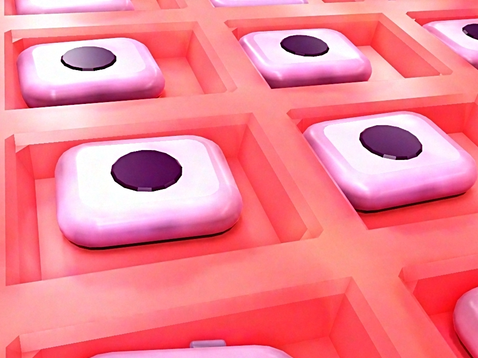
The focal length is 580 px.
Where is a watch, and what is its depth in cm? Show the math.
Pixel: (111, 186)
Opposite edges: (55, 199), (236, 185)
Size in the image = √((236 - 55)² + (199 - 185)²) = 182 px
True size ≈ 4.4 cm
Depth = focal length · true size / size in the image = 580 · 4.4 / 182 = 14.0 cm
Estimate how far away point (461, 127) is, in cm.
19.7
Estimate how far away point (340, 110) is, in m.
0.182
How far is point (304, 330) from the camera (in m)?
0.125
